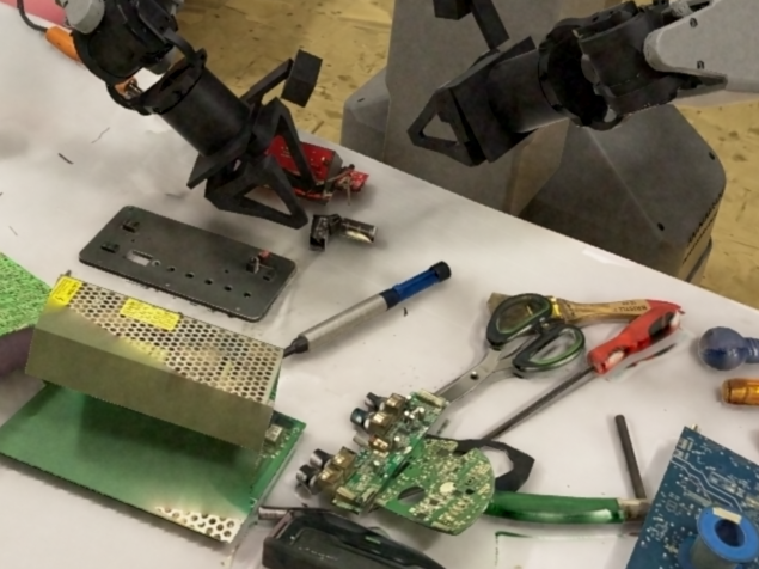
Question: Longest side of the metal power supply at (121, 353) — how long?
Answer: 177 millimeters

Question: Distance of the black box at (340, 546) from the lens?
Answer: 973 millimeters

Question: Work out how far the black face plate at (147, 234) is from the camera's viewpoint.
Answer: 1246 millimeters

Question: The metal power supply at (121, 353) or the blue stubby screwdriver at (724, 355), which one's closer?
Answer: The metal power supply

